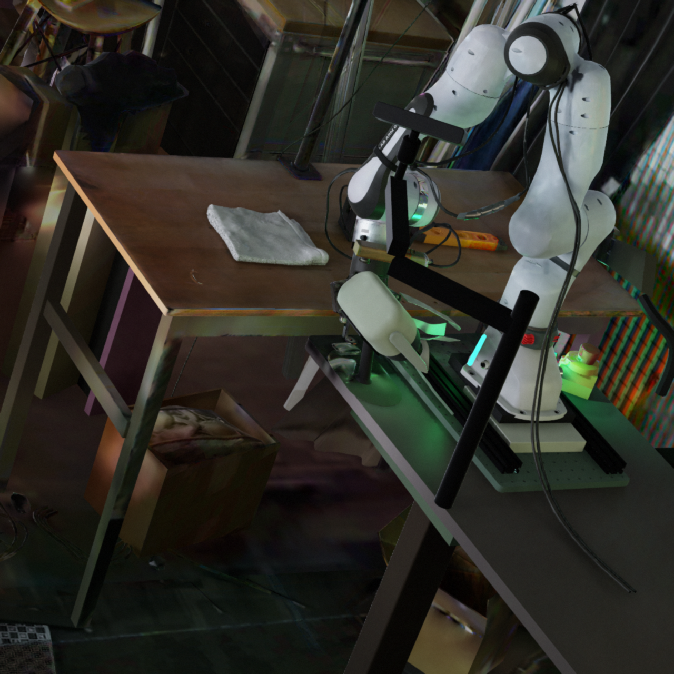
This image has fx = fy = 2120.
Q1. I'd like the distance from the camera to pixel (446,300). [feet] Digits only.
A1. 12

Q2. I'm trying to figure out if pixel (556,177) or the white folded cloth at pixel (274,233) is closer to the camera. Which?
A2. pixel (556,177)

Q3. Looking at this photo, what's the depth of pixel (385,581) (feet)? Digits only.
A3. 14

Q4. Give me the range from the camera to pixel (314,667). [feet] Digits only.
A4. 15

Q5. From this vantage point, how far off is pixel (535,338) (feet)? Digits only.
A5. 13

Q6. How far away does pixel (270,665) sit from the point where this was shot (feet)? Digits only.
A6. 15

